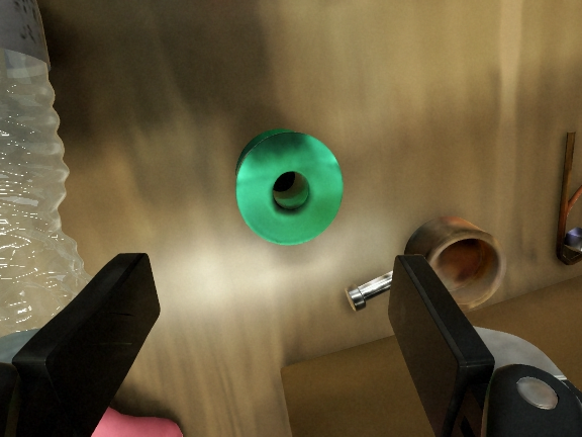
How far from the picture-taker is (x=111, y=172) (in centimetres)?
16.5

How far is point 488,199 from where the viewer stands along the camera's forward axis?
0.675 feet

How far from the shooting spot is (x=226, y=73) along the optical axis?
162 millimetres

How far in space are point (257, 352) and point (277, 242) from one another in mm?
94

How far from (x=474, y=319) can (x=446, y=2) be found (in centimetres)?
18.9

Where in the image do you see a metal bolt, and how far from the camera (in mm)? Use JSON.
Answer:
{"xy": [357, 300], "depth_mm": 193}

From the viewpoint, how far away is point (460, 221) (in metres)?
0.194

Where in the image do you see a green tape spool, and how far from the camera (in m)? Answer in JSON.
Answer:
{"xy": [304, 158], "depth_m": 0.143}

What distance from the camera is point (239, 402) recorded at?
21.5 cm

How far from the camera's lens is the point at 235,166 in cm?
17.4

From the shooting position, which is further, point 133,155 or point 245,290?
point 245,290

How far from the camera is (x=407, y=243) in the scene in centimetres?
20.1

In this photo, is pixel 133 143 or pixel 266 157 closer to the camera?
pixel 266 157

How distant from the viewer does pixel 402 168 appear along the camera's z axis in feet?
0.624

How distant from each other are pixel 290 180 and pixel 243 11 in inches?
3.28

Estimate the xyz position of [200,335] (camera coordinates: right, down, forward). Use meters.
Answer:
(-0.053, 0.069, 0.197)

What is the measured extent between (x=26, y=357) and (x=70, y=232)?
0.435 feet

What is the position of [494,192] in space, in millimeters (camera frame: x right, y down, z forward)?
(127, -16, 205)

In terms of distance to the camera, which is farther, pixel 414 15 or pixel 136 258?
pixel 414 15
